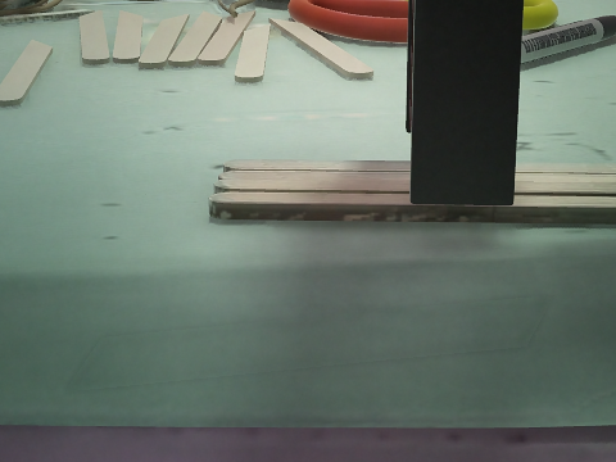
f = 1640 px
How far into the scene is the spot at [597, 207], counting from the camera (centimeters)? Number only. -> 37.8
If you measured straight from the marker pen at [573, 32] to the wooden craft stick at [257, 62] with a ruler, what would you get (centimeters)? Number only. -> 11.5
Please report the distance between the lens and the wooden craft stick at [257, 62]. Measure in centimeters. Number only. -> 56.3
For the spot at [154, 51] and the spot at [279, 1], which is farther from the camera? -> spot at [279, 1]
